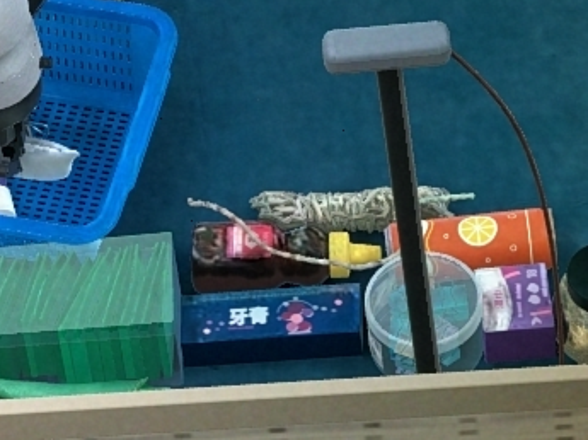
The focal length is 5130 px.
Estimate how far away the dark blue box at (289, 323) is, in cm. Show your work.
Actual span ~ 15.9 cm
Edge pixels: (180, 331), (362, 319)
Apparent span = sqrt((362 - 180)**2 + (331 - 319)**2) = 182 px
Distance = focal length * actual span / apparent span = 5130 * 15.9 / 182 = 448.2 cm
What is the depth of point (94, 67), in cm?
467.7
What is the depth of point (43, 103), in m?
4.702
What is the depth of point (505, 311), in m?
4.438
